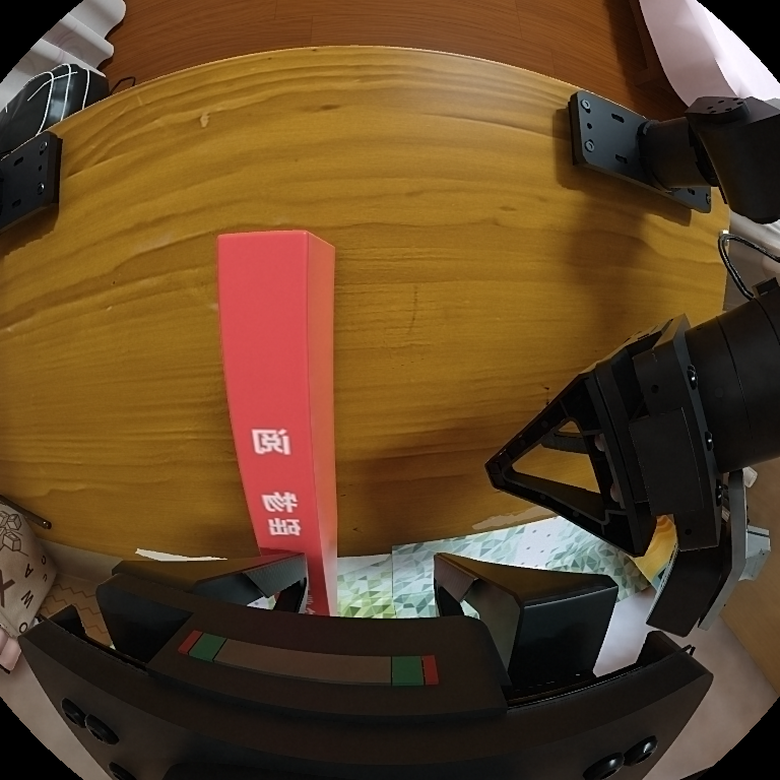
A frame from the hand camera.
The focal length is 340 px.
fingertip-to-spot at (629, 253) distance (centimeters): 33.5
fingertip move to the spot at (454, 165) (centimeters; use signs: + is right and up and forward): [5.4, 23.6, 8.7]
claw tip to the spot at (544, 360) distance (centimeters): 23.7
